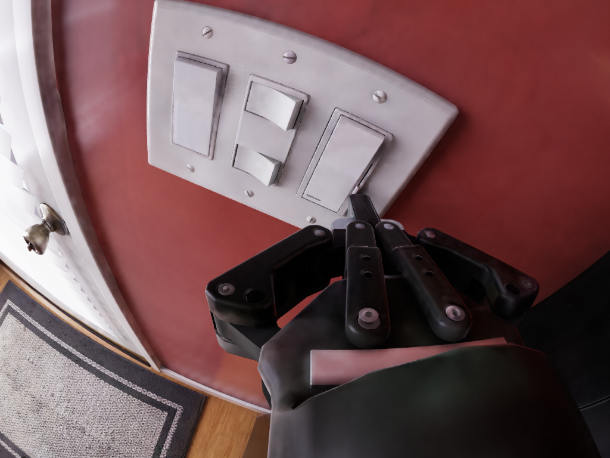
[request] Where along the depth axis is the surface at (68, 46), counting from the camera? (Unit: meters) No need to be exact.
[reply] 0.14 m
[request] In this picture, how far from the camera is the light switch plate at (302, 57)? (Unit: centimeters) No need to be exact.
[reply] 12 cm
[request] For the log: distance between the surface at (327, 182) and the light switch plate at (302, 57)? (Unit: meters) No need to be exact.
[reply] 0.07 m
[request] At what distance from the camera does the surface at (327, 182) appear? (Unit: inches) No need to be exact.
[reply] 7 in
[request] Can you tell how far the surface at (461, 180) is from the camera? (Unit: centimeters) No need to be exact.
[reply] 15 cm
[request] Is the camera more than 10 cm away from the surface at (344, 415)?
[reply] no
